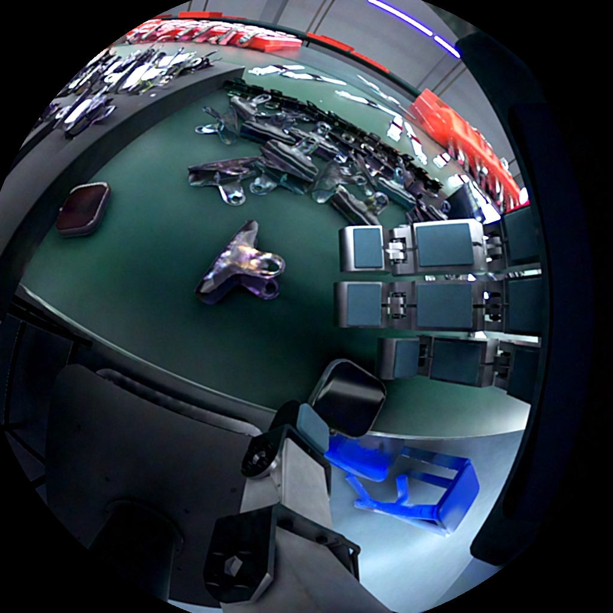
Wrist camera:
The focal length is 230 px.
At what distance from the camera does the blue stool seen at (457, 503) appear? 46.1 cm
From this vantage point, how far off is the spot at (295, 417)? 9.2 cm
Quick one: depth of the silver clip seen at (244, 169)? 12.5 cm
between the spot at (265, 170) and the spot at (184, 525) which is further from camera The spot at (184, 525)
